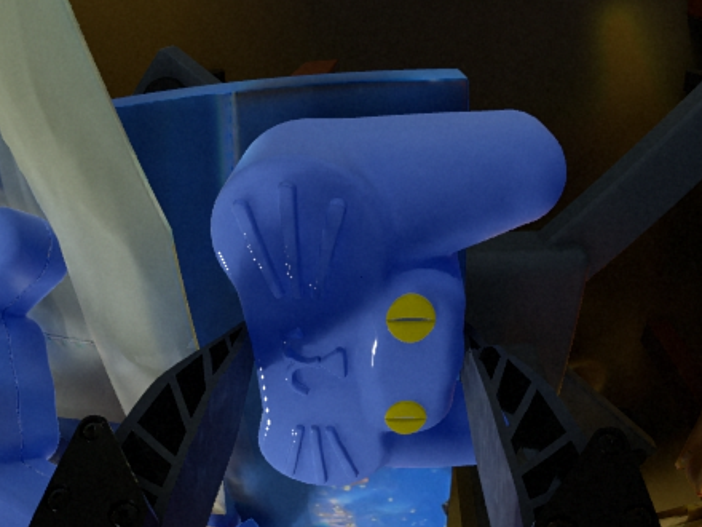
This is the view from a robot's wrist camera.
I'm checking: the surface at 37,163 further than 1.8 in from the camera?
yes

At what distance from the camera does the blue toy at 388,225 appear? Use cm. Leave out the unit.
10.4

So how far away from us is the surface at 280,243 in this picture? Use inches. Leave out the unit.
4.2

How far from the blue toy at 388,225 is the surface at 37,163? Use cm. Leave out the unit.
9.2

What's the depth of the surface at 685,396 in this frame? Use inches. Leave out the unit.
24.3

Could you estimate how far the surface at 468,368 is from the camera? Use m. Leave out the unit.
0.122

